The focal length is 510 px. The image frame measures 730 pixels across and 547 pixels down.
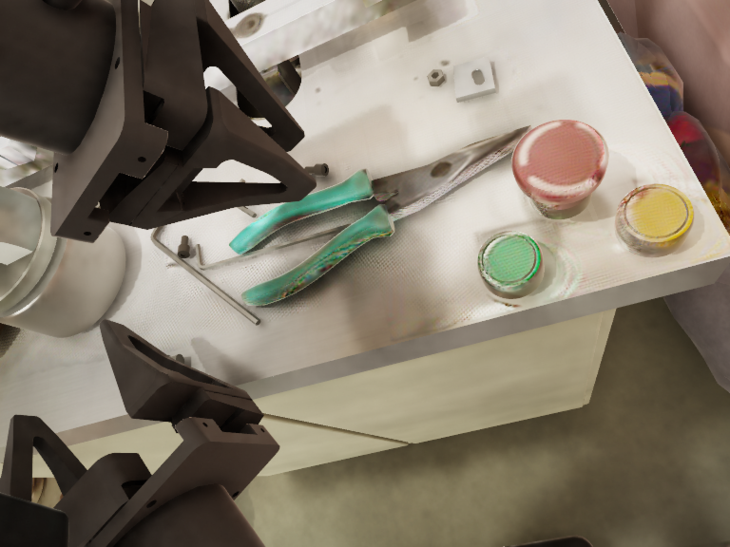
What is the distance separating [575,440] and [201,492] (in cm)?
88.6

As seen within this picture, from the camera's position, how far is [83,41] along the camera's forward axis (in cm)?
16.0

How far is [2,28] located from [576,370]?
54.5 cm

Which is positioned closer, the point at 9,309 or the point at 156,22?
the point at 156,22

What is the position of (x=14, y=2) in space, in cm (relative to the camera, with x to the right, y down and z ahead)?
(-10.1, -7.8, 14.8)

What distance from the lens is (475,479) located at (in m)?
0.974

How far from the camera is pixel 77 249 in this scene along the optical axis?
304mm

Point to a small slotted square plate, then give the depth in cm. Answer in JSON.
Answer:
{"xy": [471, 82], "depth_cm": 28.6}

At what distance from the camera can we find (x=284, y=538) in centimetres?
106.0

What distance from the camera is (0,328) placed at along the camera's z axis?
34.6cm

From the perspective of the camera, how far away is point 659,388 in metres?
0.920

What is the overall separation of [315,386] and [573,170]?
27.0cm

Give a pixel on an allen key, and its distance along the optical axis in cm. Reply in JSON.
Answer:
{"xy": [201, 267], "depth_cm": 31.1}

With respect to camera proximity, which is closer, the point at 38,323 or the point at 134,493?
the point at 134,493

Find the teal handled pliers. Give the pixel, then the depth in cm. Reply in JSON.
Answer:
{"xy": [395, 192], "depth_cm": 27.5}

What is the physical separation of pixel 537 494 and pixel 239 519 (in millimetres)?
861

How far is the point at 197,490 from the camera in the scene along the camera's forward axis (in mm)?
206

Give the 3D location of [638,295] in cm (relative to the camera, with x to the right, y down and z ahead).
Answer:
(13.2, 1.1, 24.9)

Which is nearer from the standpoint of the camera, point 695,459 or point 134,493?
point 134,493

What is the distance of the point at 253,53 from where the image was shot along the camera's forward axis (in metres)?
0.324
